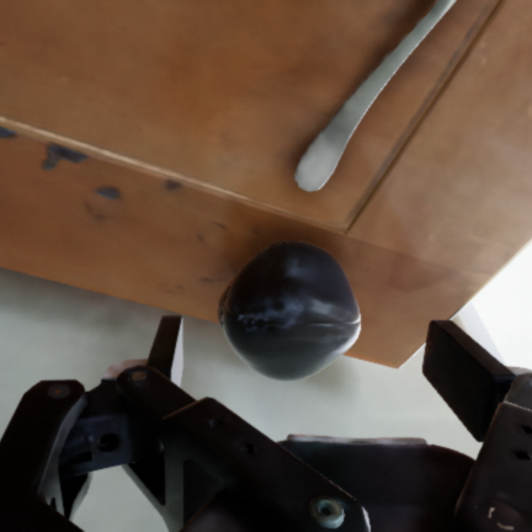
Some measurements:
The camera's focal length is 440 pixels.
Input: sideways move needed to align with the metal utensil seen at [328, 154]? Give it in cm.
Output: 1.2 centimeters to the right
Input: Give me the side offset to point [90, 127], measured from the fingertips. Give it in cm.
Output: 8.1 centimeters to the left
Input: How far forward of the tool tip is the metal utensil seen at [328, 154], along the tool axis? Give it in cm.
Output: roughly 2.3 centimeters
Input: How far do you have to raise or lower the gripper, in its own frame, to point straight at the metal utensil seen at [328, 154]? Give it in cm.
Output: 6.3 centimeters up
